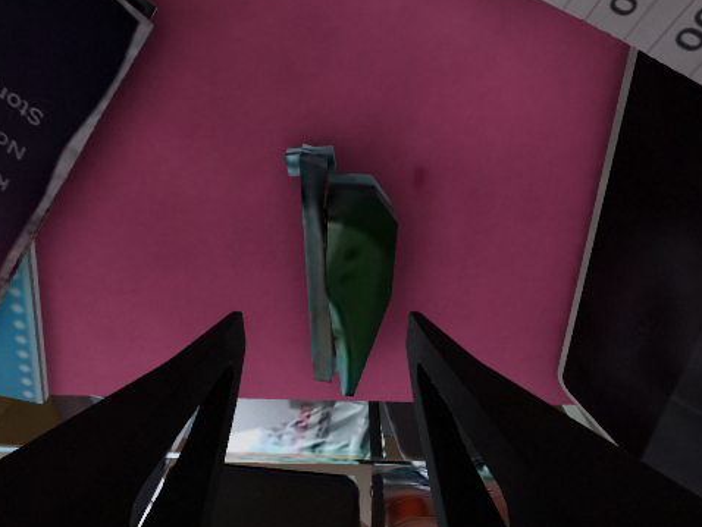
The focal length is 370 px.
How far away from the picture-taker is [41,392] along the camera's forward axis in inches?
6.50

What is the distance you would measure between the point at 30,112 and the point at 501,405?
5.36 inches

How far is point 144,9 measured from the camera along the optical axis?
0.09 meters

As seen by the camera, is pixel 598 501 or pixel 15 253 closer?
pixel 598 501

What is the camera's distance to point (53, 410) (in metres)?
0.93

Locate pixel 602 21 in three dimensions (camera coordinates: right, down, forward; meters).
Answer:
(0.048, -0.047, 0.067)

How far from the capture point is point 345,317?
130 millimetres

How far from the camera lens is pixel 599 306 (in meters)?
0.14

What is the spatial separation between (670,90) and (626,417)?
0.11 m

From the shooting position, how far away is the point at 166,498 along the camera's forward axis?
89 mm

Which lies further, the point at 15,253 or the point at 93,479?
the point at 15,253

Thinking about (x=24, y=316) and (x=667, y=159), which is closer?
(x=667, y=159)

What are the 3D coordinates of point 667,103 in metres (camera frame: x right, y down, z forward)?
(0.084, -0.044, 0.098)

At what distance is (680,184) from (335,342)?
11.2cm

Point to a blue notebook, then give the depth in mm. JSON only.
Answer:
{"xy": [21, 357], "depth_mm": 153}

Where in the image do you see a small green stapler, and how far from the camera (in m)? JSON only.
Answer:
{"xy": [363, 245], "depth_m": 0.114}

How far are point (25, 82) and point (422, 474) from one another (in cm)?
59.0

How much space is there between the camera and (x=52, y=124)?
0.10 meters

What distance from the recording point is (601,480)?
5.3cm
